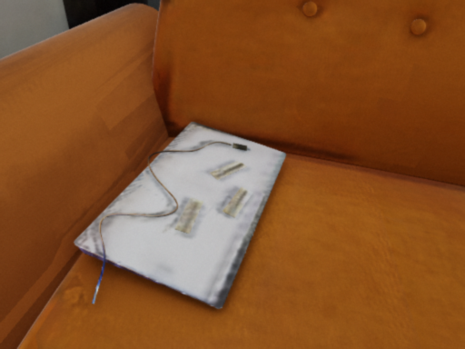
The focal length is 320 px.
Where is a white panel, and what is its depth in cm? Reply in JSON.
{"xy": [150, 226], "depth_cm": 39.0}
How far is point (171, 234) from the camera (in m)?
0.386
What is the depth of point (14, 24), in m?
0.472
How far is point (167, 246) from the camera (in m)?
0.372
